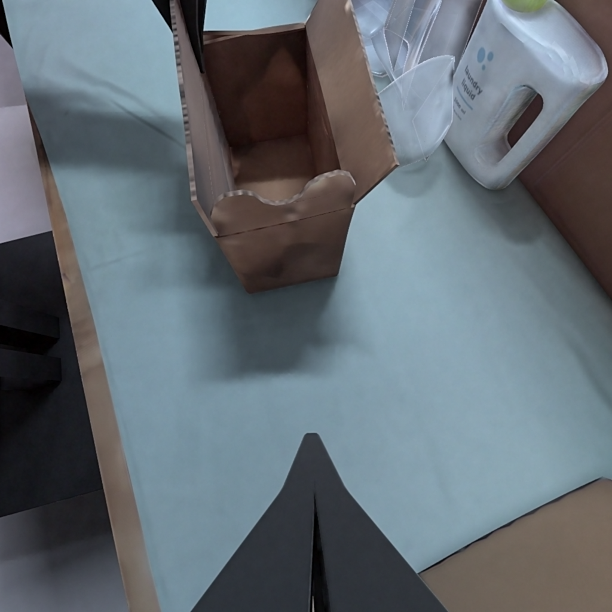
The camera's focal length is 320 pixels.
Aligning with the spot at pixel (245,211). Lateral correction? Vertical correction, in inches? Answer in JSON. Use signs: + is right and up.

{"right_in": -1.8, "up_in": 2.5}

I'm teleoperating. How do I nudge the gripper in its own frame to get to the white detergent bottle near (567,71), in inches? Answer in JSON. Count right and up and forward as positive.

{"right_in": 8.8, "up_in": 6.7, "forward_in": 9.9}

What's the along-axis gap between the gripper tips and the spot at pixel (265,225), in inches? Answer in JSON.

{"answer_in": 6.8}

